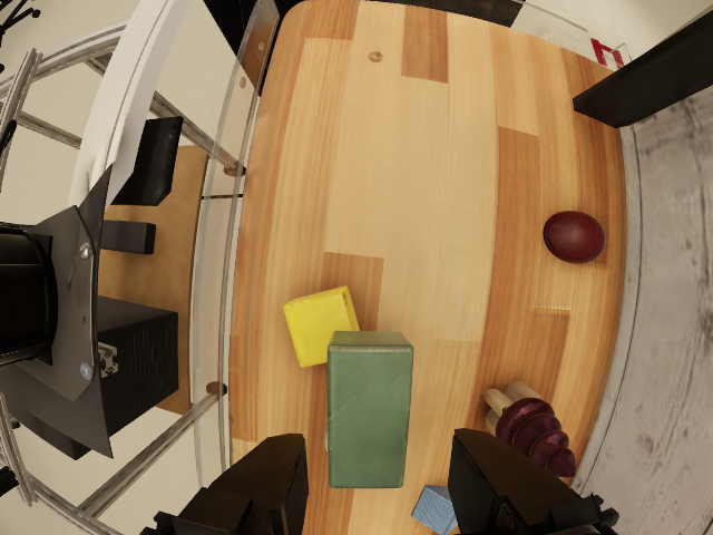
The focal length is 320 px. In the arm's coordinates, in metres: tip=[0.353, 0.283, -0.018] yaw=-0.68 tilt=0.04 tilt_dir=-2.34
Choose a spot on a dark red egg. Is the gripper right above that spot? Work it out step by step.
Dark red egg: pixel (588, 243)
Spot straight below the gripper: (375, 429)
Error right in the picture: about 0.125 m
Error up in the picture: about 0.071 m
Picture right, in the arm's axes = (cos(yaw), sin(yaw)) = (cos(-0.68), sin(-0.68)) = (0.778, -0.629)
Picture up, in the arm's axes = (-sin(yaw), cos(yaw)) = (0.629, 0.778)
Move = error right * picture right + error up * picture up = 0.125 * (0.778, -0.629) + 0.071 * (0.629, 0.778) = (0.142, -0.023) m
New position = tip + move = (0.353, 0.283) + (0.142, -0.023) = (0.495, 0.260) m
Length of the move = sqrt(0.142^2 + (-0.023)^2) = 0.144 m
Lined up (within 0.02 m)? 0.144 >= 0.02, so no
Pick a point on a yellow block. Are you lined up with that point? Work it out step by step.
Yellow block: pixel (308, 327)
Spot straight below the gripper: (375, 429)
Error right in the picture: about -0.027 m
Error up in the picture: about 0.032 m
Picture right, in the arm's axes = (cos(yaw), sin(yaw)) = (cos(-0.68), sin(-0.68)) = (0.778, -0.629)
Picture up, in the arm's axes = (-sin(yaw), cos(yaw)) = (0.629, 0.778)
Move = error right * picture right + error up * picture up = -0.027 * (0.778, -0.629) + 0.032 * (0.629, 0.778) = (-0.001, 0.042) m
New position = tip + move = (0.353, 0.283) + (-0.001, 0.042) = (0.352, 0.325) m
Length of the move = sqrt((-0.001)^2 + 0.042^2) = 0.042 m
Lined up (within 0.02 m)? 0.042 >= 0.02, so no
